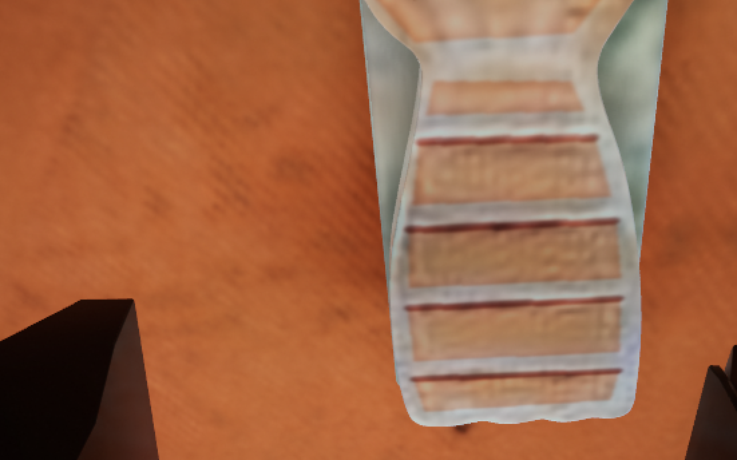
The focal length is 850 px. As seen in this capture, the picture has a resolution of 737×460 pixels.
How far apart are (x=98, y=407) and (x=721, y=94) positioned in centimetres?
10.1

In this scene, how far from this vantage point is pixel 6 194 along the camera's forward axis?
14.0 cm

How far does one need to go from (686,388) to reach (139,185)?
106mm

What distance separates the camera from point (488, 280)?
0.362ft

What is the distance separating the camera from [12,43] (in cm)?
12.5

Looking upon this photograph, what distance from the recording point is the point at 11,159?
136mm

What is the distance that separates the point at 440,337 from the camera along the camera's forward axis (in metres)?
0.12

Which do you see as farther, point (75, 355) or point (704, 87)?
point (704, 87)

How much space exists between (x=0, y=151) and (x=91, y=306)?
6.5cm

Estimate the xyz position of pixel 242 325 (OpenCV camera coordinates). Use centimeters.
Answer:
(-2.3, 1.7, 15.4)

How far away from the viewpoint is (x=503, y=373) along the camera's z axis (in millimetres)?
120

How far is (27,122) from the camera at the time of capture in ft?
0.43

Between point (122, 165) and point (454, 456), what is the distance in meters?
0.09

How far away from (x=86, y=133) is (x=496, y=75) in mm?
70

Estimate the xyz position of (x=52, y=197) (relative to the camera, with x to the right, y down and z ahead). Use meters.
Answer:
(-0.051, -0.005, 0.140)

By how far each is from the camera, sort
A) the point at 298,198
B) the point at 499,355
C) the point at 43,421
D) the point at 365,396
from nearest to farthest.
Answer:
the point at 43,421 → the point at 499,355 → the point at 298,198 → the point at 365,396

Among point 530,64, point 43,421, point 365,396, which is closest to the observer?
point 43,421

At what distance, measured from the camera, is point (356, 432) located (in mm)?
169

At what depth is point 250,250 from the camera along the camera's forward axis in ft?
0.48

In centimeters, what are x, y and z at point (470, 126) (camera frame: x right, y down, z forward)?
(1.2, -1.2, 9.8)

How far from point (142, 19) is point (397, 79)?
0.04 m

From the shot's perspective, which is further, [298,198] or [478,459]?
[478,459]

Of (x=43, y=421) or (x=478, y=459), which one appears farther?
(x=478, y=459)
